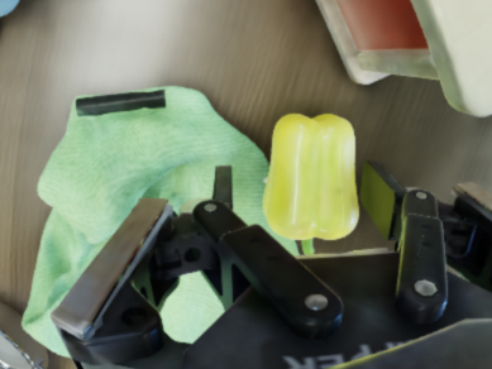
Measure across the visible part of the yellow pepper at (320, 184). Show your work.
Actual span: about 4.3 cm
Edge pixels: (265, 184), (355, 184)
Span in the image = 355 - 265 = 90 px
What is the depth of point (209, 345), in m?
0.07
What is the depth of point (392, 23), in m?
0.11
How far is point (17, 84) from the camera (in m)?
0.19
